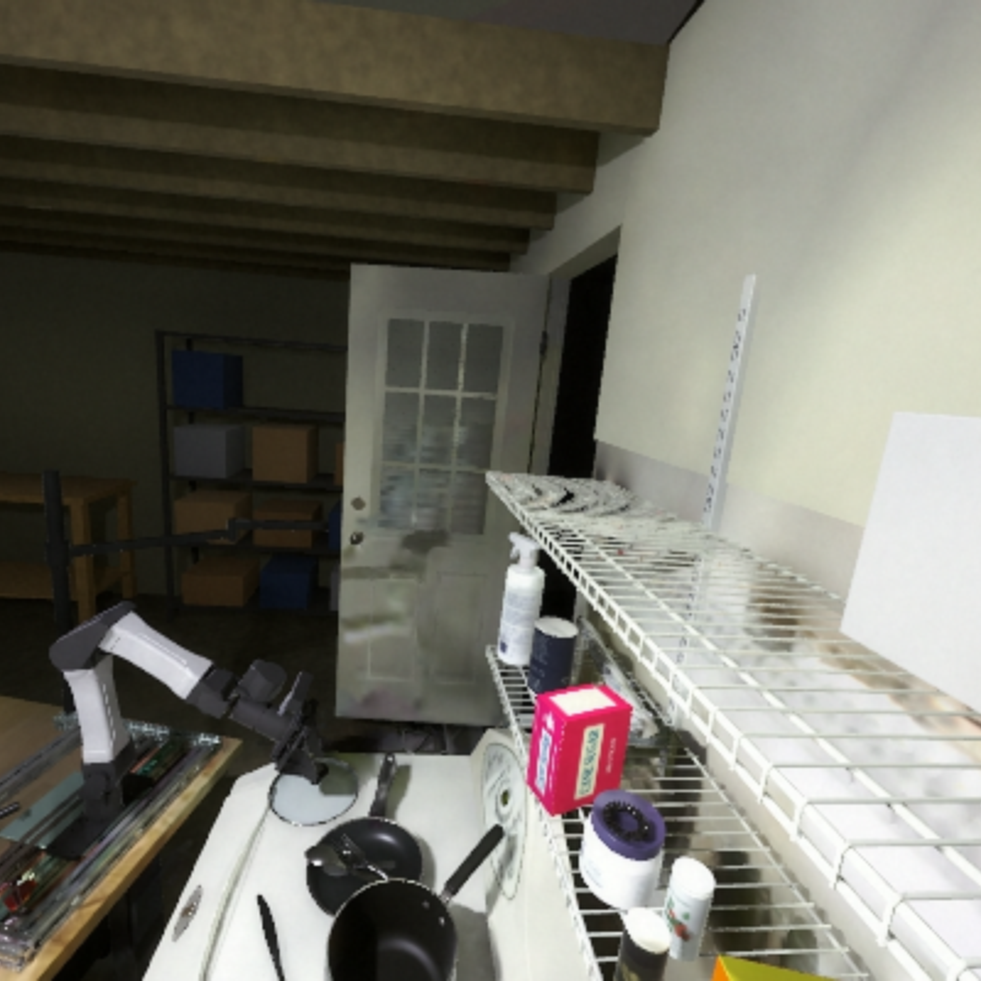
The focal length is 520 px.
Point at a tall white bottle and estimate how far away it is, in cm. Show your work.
Pixel: (516, 616)
Edge pixels: (514, 664), (526, 569)
Apparent span = √((526 − 514)² + (664 − 569)²) = 96 px
Real span ≈ 20.9 cm
Distance = focal length × real span ÷ apparent span = 520 × 20.9 ÷ 96 = 113.2 cm
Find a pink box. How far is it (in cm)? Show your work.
Pixel: (582, 739)
Edge pixels: (530, 743), (625, 755)
Apparent span = √((625 − 530)² + (755 − 743)²) = 96 px
Real span ≈ 13.9 cm
Distance = focal length × real span ÷ apparent span = 520 × 13.9 ÷ 96 = 75.3 cm
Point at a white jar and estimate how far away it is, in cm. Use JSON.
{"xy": [597, 862], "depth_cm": 60.7}
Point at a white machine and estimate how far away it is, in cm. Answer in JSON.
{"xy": [202, 918], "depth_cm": 89.0}
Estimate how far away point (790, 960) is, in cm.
69.2
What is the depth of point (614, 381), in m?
1.348
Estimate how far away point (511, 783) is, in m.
1.039
